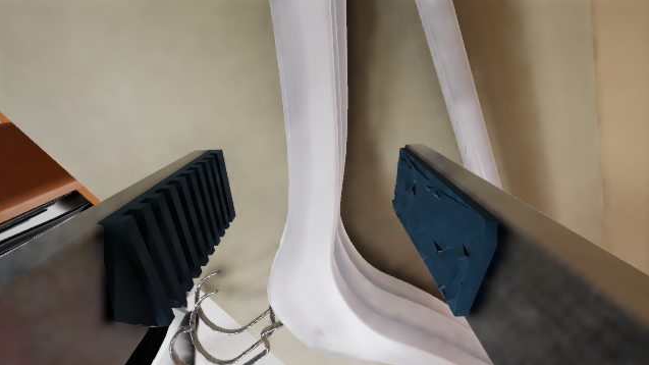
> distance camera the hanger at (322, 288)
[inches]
5.3 inches.
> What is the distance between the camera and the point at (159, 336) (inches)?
42.8 inches.
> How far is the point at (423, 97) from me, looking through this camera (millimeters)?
143 millimeters.
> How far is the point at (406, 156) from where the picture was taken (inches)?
2.7 inches.
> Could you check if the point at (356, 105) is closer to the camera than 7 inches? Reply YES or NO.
YES.
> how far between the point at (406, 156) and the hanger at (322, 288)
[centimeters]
9.9 centimeters.
